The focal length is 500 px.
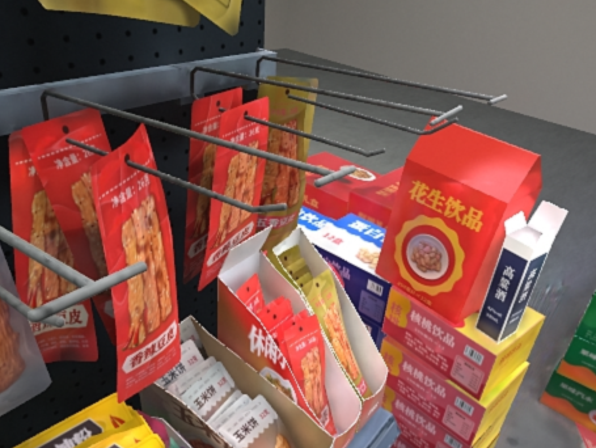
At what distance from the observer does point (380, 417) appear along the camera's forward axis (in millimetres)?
702

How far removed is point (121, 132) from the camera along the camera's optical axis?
1.697ft

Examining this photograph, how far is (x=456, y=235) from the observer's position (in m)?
0.95

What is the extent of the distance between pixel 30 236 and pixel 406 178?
0.74m

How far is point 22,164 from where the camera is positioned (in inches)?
15.73

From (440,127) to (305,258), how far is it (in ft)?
1.03

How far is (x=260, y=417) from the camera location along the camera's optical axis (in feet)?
1.93

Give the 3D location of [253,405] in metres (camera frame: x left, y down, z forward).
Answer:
(0.053, 0.220, 0.594)

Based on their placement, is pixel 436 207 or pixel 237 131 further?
pixel 436 207

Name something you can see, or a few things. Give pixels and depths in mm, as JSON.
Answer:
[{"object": "red gable gift box", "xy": [463, 235], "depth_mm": 935}]

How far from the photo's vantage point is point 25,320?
16.74 inches

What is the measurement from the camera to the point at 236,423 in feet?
1.87

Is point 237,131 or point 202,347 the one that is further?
point 202,347

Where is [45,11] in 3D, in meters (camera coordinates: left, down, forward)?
(0.197, -0.165, 0.427)

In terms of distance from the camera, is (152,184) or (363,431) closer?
(152,184)

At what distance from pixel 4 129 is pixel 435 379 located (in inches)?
36.49

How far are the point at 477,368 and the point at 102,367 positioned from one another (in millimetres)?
708

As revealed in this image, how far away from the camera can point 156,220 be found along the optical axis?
0.41 meters
